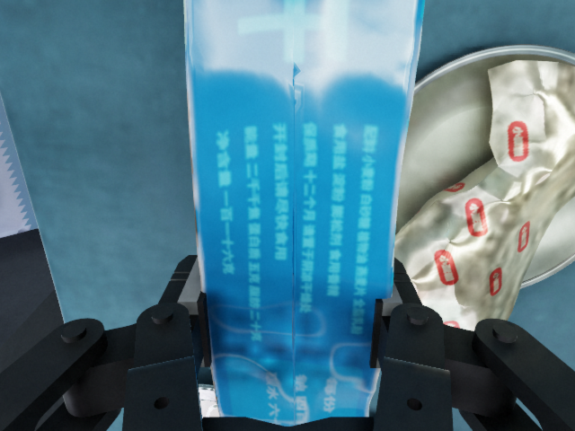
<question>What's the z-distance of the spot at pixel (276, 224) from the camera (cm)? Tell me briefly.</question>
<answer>Maybe 9.7 centimetres.</answer>
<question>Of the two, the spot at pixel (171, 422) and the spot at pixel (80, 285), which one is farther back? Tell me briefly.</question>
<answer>the spot at pixel (80, 285)</answer>
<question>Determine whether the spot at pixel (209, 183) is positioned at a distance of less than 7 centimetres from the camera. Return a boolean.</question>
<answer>False</answer>
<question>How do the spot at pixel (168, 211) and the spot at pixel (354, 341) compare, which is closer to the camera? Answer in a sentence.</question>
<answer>Pretty sure it's the spot at pixel (354, 341).</answer>
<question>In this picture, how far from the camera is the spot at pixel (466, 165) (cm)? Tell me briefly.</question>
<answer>Around 21.3 centimetres.</answer>
